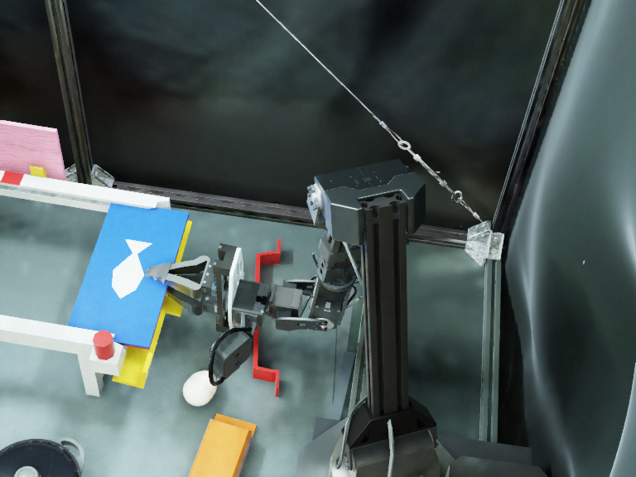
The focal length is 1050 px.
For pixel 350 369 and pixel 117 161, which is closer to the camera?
pixel 350 369

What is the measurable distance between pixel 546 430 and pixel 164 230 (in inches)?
21.52

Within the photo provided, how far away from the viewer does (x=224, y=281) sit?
1307 mm

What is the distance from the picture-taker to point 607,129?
0.983 m

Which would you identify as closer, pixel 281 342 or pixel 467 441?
pixel 467 441

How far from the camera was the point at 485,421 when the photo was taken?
1346mm

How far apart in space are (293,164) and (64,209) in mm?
345

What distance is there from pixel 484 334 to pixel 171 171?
0.501m

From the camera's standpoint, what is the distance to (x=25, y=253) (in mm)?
1481

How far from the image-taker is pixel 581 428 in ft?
3.725

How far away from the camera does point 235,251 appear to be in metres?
1.262

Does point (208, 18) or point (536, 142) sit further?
point (536, 142)

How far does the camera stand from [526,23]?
1.229 metres

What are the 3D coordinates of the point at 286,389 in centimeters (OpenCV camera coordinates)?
(-4.1, 19.7, 137.7)

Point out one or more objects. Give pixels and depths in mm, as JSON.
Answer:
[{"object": "red bent bar", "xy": [267, 373], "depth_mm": 1367}, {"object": "toy egg", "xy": [196, 394], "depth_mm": 1327}, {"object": "pin", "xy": [104, 349], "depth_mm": 1217}, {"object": "rectangular panel", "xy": [109, 305], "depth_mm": 1291}]

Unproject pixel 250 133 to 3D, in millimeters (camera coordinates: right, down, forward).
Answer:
(-92, -143, 1439)

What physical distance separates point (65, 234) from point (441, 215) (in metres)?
0.541

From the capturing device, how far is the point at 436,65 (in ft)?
4.261
